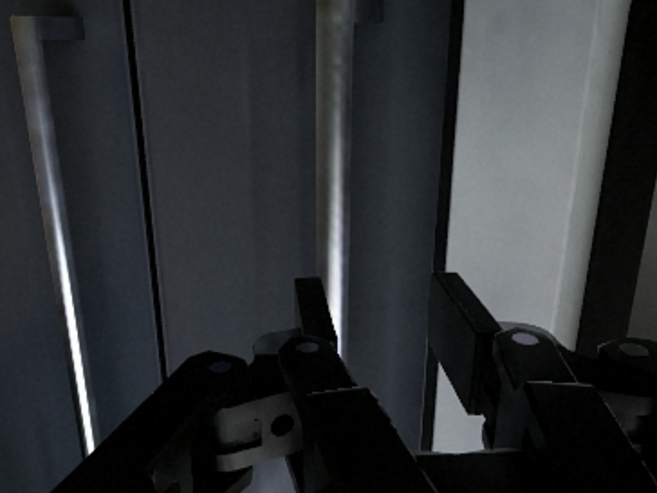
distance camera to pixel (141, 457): 0.090 meters.
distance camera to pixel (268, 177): 0.273 meters.
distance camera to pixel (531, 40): 0.195 meters.
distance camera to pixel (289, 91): 0.256 meters.
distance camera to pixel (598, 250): 0.505 meters.
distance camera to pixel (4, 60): 0.324 meters.
